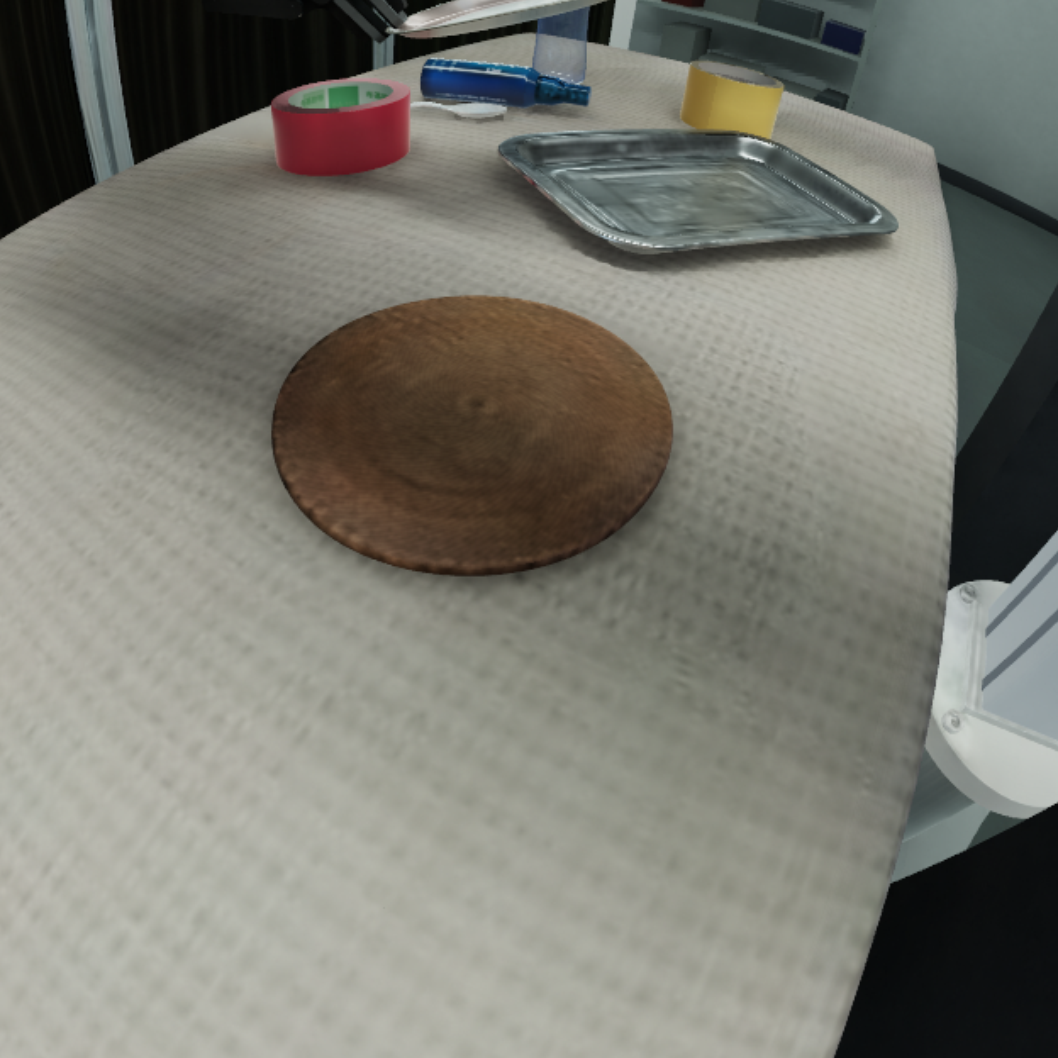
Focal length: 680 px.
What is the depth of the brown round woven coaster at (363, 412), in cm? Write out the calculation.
Physical span ≈ 15.1 cm
Edge pixels: (271, 435), (673, 435)
Span in the image = 673 - 271 = 402 px
Depth = focal length × physical span / span in the image = 680 × 15.1 / 402 = 25.5 cm
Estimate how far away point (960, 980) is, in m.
0.222
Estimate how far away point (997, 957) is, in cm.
20.8
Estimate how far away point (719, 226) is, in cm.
40.3
